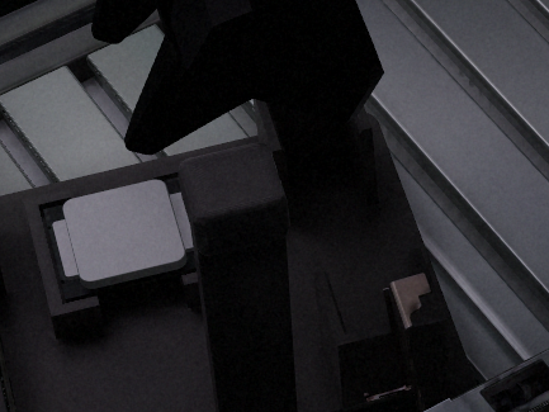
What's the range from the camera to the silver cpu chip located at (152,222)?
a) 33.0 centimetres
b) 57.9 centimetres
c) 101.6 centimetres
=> c
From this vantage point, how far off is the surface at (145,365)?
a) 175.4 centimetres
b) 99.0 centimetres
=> b
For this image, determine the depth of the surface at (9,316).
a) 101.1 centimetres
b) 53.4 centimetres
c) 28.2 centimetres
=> a
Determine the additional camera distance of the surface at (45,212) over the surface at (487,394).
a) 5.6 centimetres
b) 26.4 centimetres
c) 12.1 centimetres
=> b
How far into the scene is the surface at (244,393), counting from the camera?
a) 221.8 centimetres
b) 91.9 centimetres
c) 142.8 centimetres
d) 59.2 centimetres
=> b
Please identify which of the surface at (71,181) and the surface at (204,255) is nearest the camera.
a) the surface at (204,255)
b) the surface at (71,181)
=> a
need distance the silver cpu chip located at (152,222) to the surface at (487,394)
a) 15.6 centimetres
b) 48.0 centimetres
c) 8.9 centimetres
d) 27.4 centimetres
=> d
